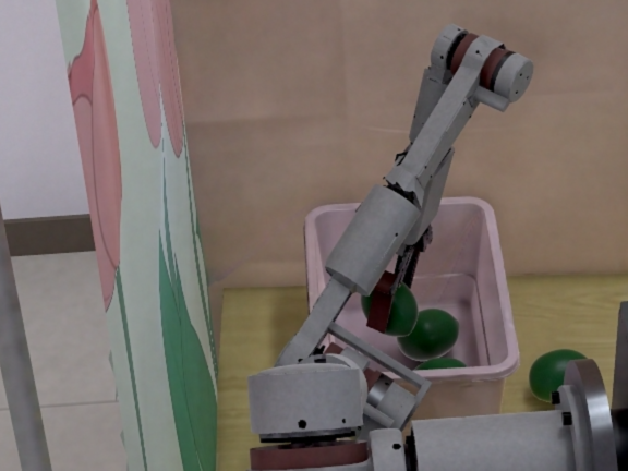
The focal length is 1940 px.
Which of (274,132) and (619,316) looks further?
(274,132)

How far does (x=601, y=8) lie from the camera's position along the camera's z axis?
2037mm

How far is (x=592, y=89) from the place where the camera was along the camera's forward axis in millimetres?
2107

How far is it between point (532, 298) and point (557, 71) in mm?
303

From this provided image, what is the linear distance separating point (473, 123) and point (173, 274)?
431mm

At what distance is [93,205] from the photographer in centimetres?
135.1

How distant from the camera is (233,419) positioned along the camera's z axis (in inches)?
84.15

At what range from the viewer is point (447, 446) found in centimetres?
141.4

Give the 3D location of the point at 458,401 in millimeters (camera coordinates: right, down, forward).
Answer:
(150, 173, 2021)

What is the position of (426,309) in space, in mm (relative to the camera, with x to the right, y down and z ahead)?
(126, 82, 2179)

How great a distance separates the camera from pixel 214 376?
7.061 ft

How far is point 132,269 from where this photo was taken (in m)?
1.53

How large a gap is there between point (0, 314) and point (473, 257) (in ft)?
3.17

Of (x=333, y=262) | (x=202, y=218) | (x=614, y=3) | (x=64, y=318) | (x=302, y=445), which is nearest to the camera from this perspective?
(x=302, y=445)

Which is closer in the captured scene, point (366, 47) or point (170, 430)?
point (170, 430)

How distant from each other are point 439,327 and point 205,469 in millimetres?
319

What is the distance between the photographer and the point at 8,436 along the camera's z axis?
3.17 m
